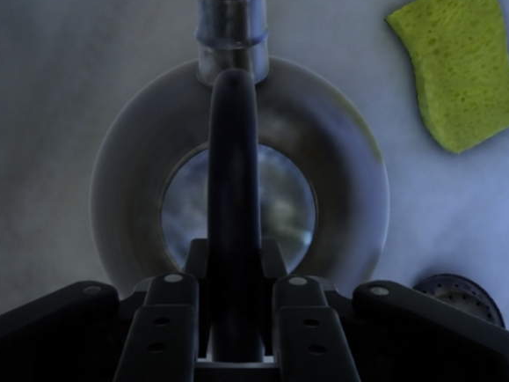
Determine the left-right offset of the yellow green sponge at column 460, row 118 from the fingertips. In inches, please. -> Something like 6.5 inches to the right.
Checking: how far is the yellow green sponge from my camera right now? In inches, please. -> Maybe 14.7 inches.
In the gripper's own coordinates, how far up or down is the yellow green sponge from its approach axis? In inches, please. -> Looks like 1.4 inches up.
